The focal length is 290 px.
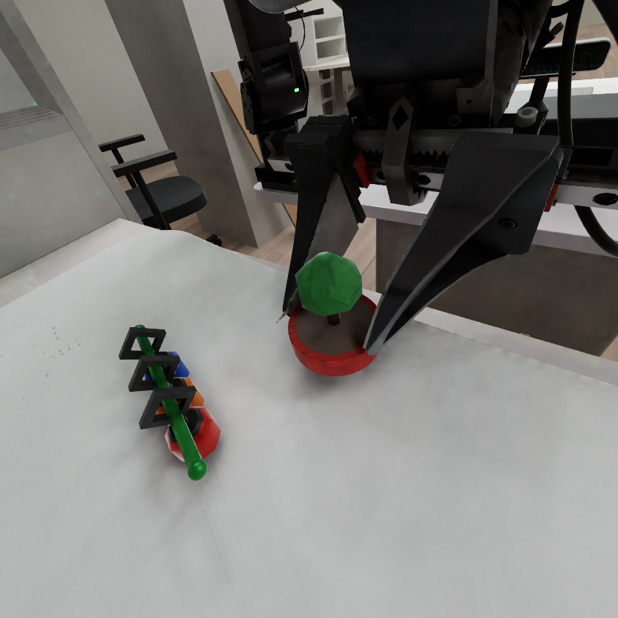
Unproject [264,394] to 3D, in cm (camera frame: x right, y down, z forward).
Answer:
(-2.0, 3.6, 13.0)

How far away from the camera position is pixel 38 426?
135 mm

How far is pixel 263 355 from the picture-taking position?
14.4cm

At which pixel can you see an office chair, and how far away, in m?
(156, 196), 1.283 m

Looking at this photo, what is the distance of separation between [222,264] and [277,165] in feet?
0.266

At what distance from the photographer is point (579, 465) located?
9.7 centimetres

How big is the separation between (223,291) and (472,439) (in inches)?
5.84

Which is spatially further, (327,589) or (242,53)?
(242,53)

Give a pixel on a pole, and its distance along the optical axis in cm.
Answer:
(181,435), 9.2 cm

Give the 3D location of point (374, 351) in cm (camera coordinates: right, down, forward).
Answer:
(2.3, 1.4, 10.6)

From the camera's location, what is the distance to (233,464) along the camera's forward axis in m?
0.112

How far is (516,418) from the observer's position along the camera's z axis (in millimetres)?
109

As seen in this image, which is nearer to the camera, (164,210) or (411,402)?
(411,402)

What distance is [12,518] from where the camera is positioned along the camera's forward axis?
0.110 meters

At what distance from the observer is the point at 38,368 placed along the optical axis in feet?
0.525

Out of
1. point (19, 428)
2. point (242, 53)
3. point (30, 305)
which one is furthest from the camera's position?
point (242, 53)

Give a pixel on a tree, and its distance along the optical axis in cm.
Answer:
(334,301), 9.3 cm

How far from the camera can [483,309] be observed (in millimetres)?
474

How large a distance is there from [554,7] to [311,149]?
0.480ft

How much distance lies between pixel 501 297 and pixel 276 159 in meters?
0.426
